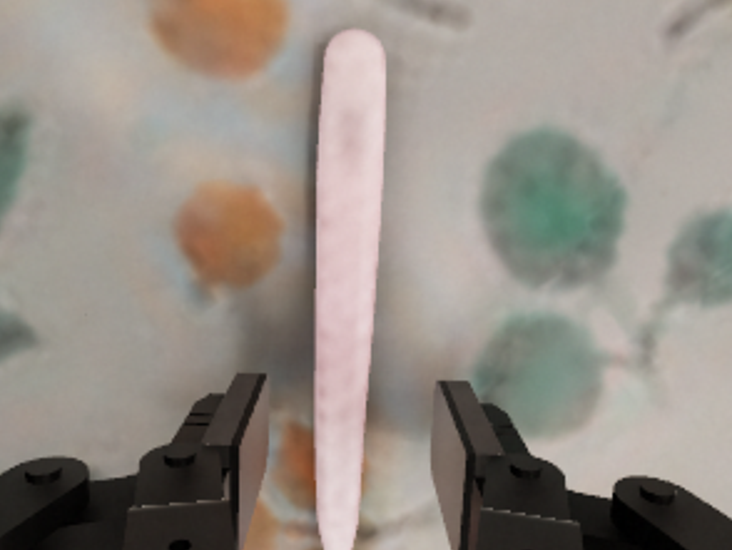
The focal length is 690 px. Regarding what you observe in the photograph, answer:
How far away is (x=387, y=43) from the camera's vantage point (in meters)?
0.145

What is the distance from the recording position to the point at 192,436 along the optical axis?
0.414 ft

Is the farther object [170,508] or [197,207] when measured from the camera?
[197,207]

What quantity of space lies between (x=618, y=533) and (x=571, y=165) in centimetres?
7.9

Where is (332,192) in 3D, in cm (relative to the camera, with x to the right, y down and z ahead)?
(-0.7, -1.7, 14.4)

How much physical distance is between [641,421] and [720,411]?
1.9cm

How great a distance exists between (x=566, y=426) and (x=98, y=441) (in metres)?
0.110

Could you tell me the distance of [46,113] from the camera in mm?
147

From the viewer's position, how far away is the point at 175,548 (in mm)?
79

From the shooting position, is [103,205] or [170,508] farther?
[103,205]

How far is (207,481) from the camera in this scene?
102mm

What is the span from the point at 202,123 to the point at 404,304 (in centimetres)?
6.0

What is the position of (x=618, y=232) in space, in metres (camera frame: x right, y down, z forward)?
(0.057, -0.010, 0.155)

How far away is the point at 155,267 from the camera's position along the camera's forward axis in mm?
154

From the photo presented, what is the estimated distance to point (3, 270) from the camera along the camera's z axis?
0.154 metres

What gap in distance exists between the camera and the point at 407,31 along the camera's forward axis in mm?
145

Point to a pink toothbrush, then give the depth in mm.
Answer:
[344,384], 152 mm

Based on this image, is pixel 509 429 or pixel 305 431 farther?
pixel 305 431
